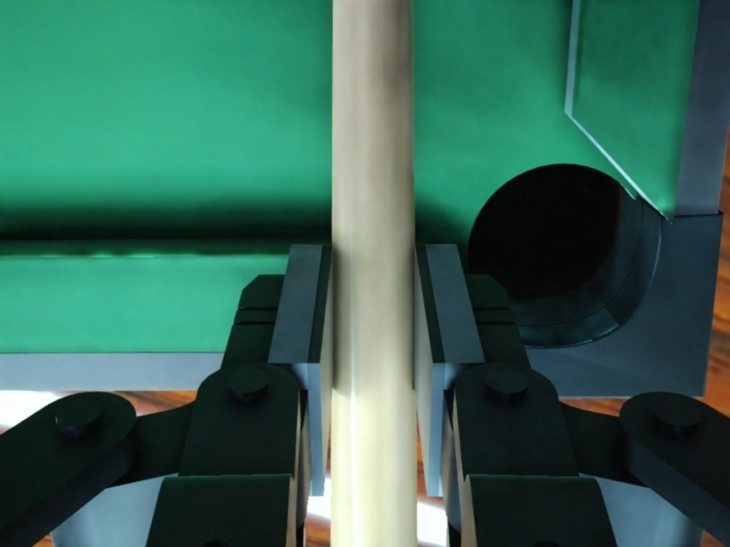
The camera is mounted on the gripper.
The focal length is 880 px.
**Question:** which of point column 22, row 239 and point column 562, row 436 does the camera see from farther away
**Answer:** point column 22, row 239

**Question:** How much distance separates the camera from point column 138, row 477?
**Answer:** 9.7 cm

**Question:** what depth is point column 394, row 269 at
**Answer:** 13.6 cm

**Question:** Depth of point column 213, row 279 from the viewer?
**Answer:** 17.1 cm

